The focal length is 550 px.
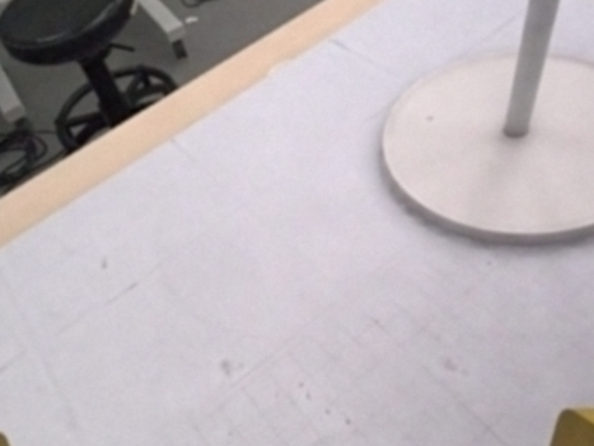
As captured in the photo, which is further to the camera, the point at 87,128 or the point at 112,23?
the point at 87,128

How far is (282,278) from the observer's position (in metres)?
0.418

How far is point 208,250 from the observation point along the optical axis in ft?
1.473

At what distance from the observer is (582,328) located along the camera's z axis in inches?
13.84

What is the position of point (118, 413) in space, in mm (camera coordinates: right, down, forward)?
(-124, 131, 368)

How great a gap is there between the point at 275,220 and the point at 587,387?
0.249 m

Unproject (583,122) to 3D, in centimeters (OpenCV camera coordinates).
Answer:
(22.0, -7.6, 44.7)

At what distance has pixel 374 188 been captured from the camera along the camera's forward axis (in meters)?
0.460

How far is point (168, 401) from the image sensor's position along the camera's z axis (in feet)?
1.204

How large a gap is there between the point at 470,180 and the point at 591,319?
0.433ft

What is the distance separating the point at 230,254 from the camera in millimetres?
442

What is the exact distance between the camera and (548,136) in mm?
443

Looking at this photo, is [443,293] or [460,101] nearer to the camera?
[443,293]

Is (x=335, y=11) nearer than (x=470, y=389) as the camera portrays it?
No

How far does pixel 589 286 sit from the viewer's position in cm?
37.0

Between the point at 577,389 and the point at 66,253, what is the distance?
0.403 meters

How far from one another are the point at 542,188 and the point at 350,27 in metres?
0.298
